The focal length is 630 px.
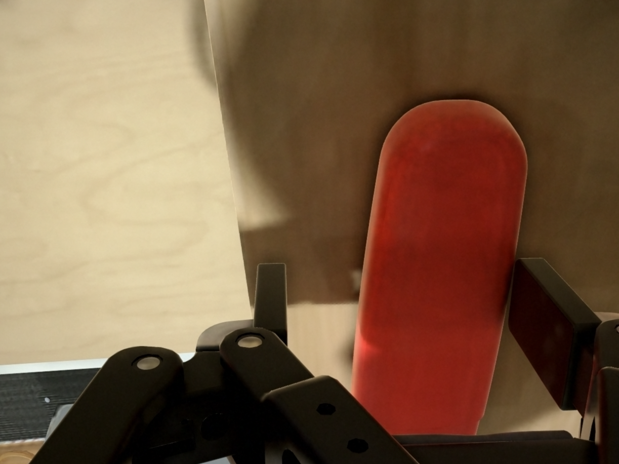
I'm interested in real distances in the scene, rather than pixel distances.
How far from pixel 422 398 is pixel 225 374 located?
0.280 feet

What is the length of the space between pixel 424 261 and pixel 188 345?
6.84 inches

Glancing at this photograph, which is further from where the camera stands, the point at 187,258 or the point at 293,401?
the point at 187,258

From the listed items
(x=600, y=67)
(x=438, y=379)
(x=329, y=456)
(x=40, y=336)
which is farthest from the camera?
(x=40, y=336)

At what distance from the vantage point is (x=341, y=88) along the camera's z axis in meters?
0.147

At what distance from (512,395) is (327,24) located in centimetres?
14.6

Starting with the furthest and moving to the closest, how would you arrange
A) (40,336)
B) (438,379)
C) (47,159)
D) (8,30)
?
(40,336)
(47,159)
(8,30)
(438,379)

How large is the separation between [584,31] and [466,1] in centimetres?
2.9

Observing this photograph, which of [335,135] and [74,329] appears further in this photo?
[74,329]

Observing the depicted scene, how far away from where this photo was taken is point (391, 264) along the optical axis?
15.6 cm

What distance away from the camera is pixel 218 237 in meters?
0.262

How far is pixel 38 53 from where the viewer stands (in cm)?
21.2

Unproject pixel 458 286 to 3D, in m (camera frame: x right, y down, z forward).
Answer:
(0.038, 0.014, 0.160)

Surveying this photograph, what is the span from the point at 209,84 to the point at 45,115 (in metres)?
0.060

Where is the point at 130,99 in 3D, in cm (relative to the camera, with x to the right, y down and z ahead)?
(-6.4, -4.7, 22.4)

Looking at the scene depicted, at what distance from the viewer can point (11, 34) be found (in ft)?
0.683

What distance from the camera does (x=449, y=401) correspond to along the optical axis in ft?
0.611

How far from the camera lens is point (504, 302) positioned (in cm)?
16.6

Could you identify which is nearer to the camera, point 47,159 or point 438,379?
point 438,379

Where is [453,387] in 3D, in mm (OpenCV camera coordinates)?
(42, 45, 183)

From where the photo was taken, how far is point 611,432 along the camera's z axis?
0.087 m

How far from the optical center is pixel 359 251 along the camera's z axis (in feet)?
0.579

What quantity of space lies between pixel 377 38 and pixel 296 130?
0.096 ft
